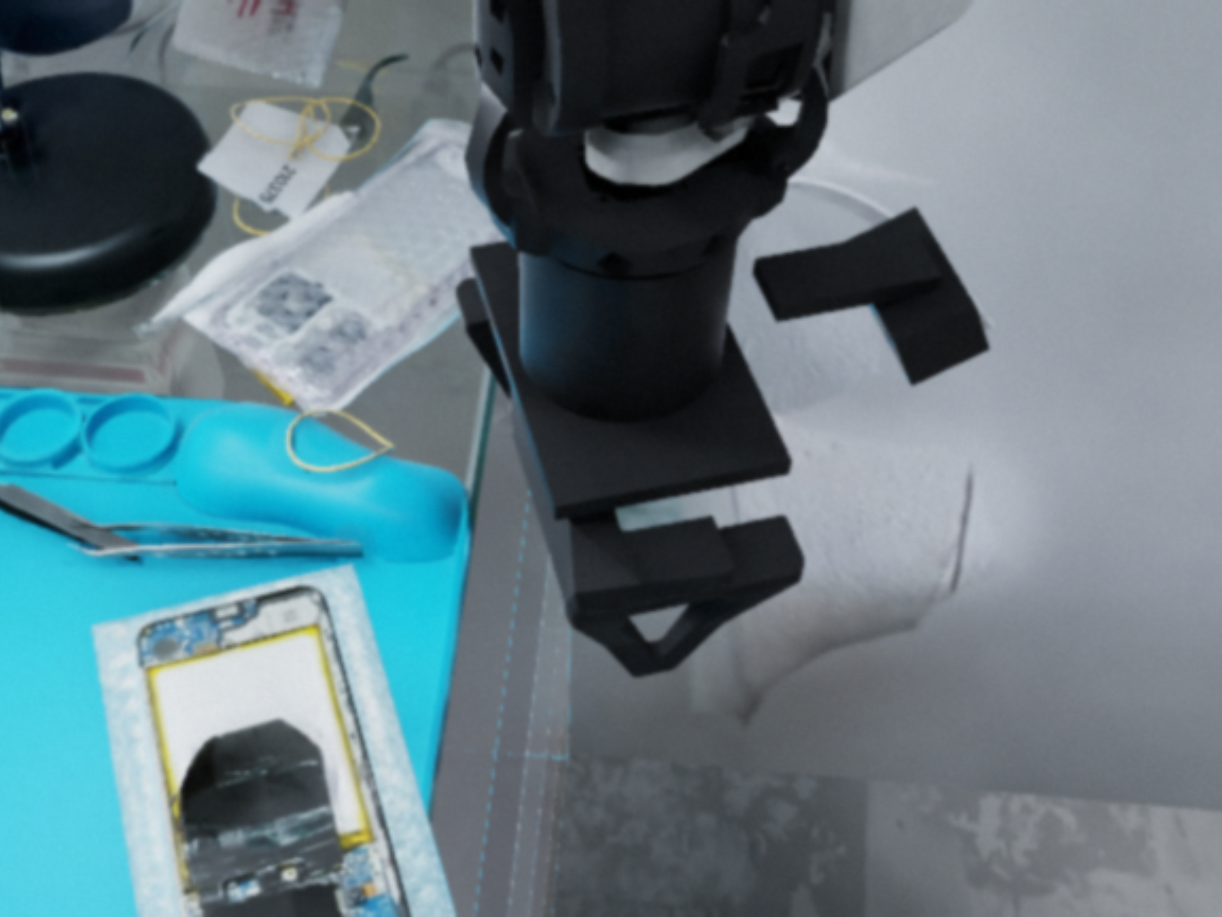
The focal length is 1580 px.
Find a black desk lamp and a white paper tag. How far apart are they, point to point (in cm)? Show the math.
Black desk lamp: pixel (43, 200), depth ~ 76.4 cm
White paper tag: pixel (232, 158), depth ~ 80.1 cm
Difference in the image plane ~ 9.0 cm
Depth difference = 80.1 - 76.4 = 3.7 cm
Straight-line distance = sqrt(difference in the image plane**2 + depth difference**2) = sqrt(9.0**2 + 3.7**2) = 9.7 cm
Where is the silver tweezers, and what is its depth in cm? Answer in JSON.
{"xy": [18, 502], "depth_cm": 66.5}
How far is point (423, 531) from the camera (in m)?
0.650
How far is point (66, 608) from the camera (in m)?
0.646
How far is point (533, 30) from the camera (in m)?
0.339
